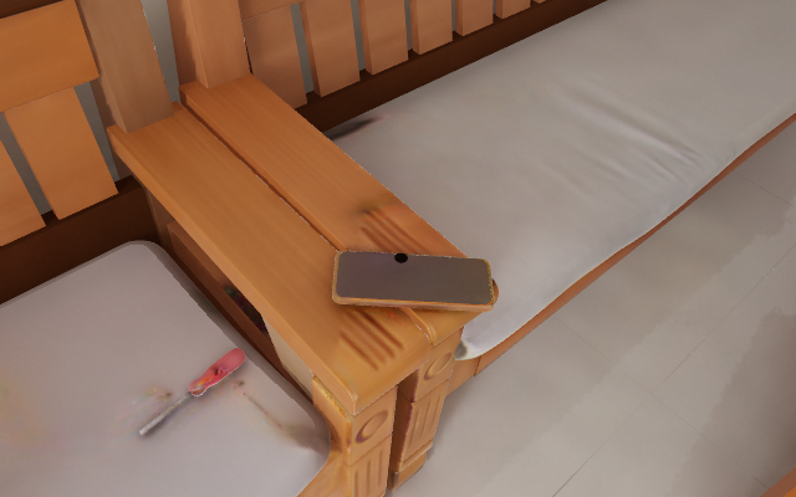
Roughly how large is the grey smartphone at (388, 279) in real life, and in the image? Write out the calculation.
Physical size ≈ 18.6 cm
Edge pixels: (333, 276), (492, 285)
Size in the image = √((492 − 333)² + (285 − 276)²) = 159 px
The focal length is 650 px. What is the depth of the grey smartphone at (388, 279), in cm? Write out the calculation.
Distance = focal length × physical size / size in the image = 650 × 18.6 / 159 = 76.0 cm
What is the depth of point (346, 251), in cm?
78.5
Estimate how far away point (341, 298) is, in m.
0.736
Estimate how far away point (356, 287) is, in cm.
74.8
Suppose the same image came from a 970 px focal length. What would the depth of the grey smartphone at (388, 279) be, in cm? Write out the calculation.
Distance = focal length × physical size / size in the image = 970 × 18.6 / 159 = 113.5 cm
